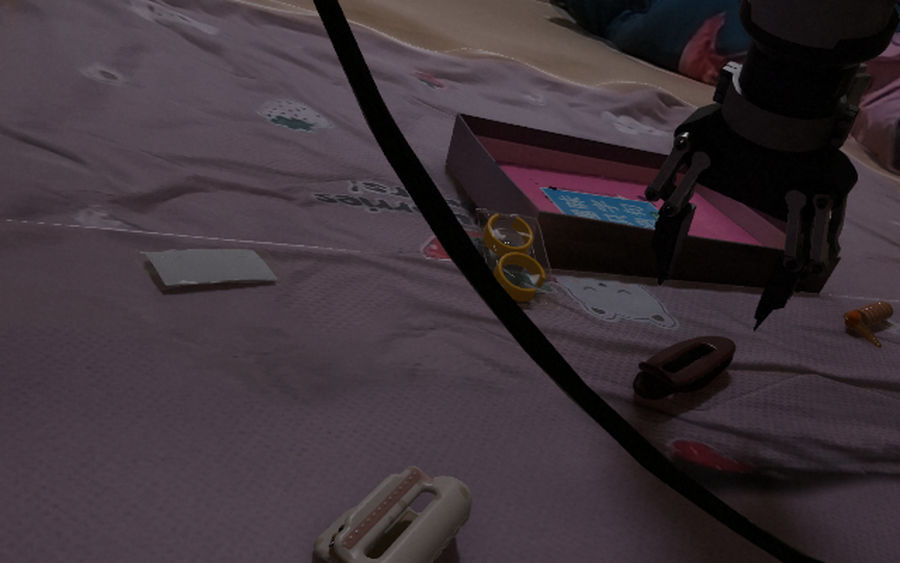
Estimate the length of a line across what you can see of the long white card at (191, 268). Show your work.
True size ~ 8.6 cm
Edges: (142, 270), (279, 267)
Apparent size = sqrt((279 - 142)**2 + (270 - 267)**2) = 137 px
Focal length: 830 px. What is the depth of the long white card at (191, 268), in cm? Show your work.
Distance = focal length * true size / apparent size = 830 * 8.6 / 137 = 52.1 cm
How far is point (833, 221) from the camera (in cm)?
45.1
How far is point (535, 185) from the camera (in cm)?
83.4
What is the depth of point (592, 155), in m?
0.906
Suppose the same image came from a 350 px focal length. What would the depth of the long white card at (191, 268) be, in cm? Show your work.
Distance = focal length * true size / apparent size = 350 * 8.6 / 137 = 22.0 cm
